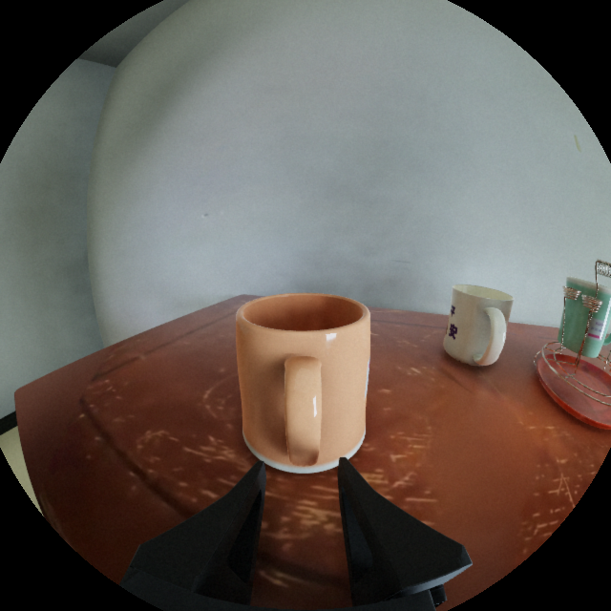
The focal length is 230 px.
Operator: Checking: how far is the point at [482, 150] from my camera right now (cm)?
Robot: Close to 31.3 cm.
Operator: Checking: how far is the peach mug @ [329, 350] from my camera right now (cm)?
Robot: Close to 10.8 cm.
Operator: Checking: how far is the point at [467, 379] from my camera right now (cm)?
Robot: Close to 21.3 cm.
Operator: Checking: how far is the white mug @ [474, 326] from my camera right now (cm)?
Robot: Close to 22.3 cm.
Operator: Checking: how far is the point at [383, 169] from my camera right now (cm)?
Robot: Close to 41.6 cm.
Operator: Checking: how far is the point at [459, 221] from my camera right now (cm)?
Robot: Close to 38.3 cm.
